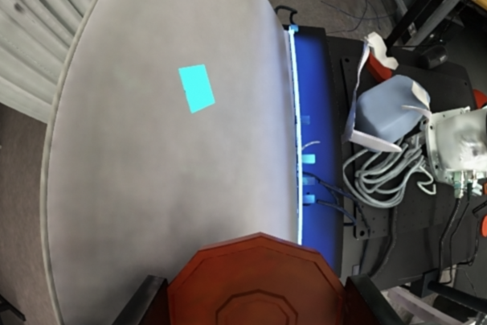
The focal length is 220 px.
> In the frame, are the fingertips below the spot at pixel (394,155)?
yes
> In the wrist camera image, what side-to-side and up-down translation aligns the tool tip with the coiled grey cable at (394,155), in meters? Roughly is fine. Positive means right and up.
[0.27, 0.01]
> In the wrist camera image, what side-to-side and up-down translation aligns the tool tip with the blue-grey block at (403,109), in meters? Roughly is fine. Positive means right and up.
[0.24, 0.09]
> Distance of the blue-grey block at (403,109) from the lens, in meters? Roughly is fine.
0.30
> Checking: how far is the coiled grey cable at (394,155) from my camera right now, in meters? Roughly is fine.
0.37
